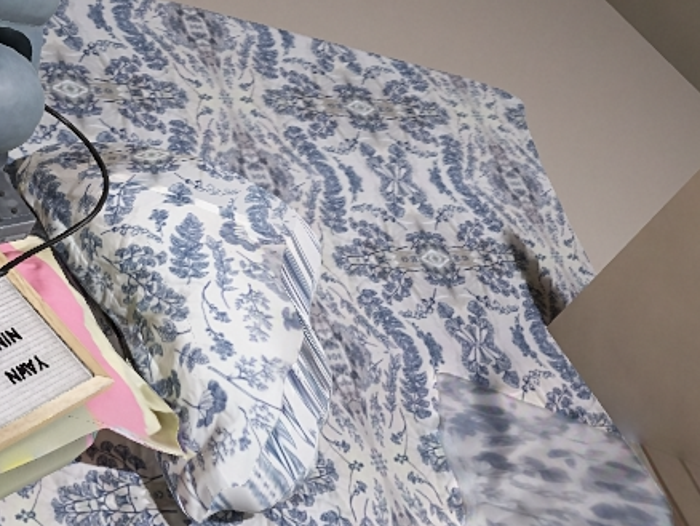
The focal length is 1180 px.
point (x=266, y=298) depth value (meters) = 1.40
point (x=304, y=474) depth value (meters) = 1.39
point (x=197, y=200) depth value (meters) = 1.48
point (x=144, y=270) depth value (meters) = 1.40
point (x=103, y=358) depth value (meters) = 1.32
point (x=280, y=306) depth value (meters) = 1.41
